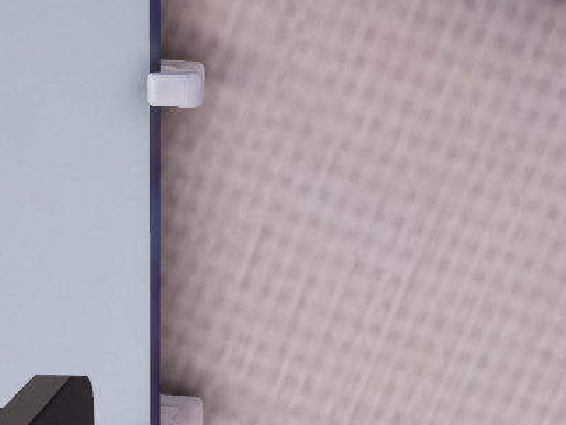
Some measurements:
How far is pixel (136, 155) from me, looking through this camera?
The distance from the camera to pixel (136, 155) is 364 mm.

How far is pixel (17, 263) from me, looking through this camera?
The distance from the camera to pixel (17, 263) is 348 mm.

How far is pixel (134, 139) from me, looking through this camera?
The distance from the camera to pixel (134, 139) is 363 mm.

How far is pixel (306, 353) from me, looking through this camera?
The distance from the camera to pixel (306, 353) is 414 mm.

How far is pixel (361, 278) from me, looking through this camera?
The distance from the camera to pixel (361, 278) is 405 mm.

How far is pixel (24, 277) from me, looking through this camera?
The distance from the camera to pixel (24, 277) is 350 mm.

